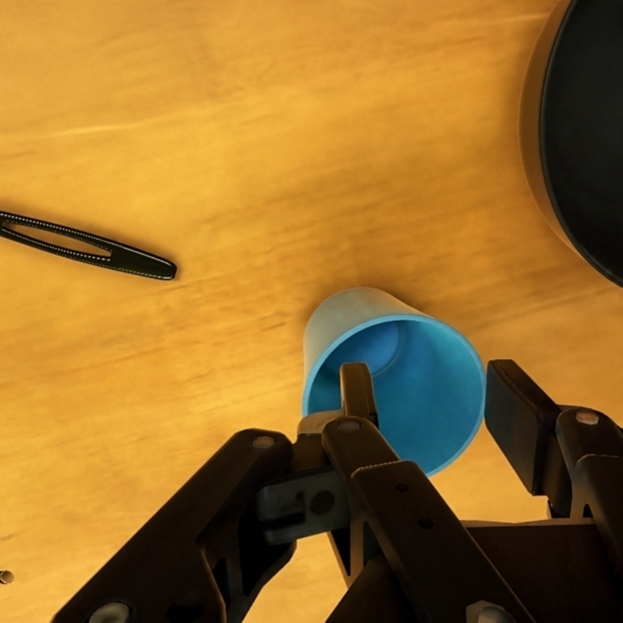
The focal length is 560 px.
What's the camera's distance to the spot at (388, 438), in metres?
About 0.267 m
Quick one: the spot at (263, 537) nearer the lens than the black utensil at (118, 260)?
Yes
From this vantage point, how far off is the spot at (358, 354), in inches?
About 12.1 in
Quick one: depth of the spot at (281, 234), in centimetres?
About 28.9 cm
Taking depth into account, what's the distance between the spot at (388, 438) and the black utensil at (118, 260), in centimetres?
About 15.7 cm
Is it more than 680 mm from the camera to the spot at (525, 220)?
No
